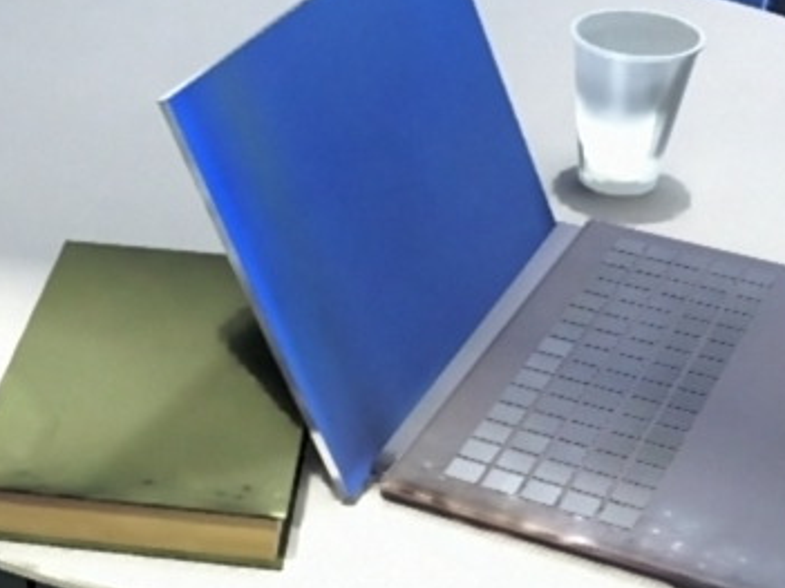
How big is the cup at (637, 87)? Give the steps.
Real size ≈ 11.4 cm
Endpoints: (637, 9), (637, 193)
Apparent size = 193 - 9 = 184 px
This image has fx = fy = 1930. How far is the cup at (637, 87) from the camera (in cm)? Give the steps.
Distance from the camera = focal length × real size / apparent size = 1930 × 11.4 / 184 = 119.6 cm
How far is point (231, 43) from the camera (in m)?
1.38
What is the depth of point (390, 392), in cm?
92.2
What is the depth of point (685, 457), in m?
0.90
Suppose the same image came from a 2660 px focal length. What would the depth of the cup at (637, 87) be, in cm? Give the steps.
Distance from the camera = focal length × real size / apparent size = 2660 × 11.4 / 184 = 164.8 cm
